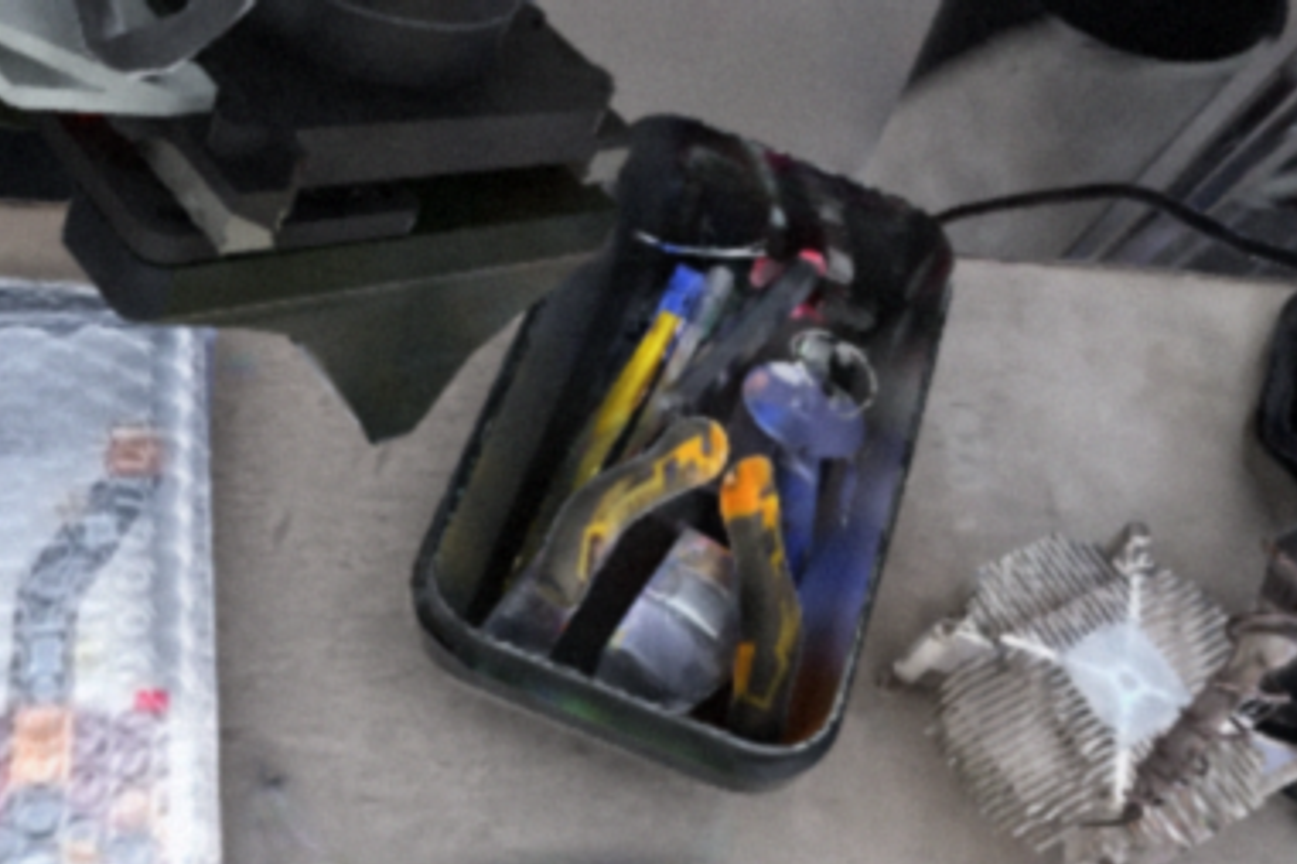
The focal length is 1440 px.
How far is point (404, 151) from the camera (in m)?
0.22
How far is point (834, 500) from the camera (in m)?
0.42
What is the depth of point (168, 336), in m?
0.41
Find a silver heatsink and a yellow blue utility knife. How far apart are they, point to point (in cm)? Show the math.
Silver heatsink: pixel (1063, 626), depth ~ 38.5 cm
Yellow blue utility knife: pixel (592, 435), depth ~ 42.6 cm
Gap across the image ~ 13.4 cm
Depth gap = 42.6 - 38.5 = 4.1 cm
Distance = sqrt(gap across the image**2 + depth gap**2) = sqrt(13.4**2 + 4.1**2) = 14.0 cm
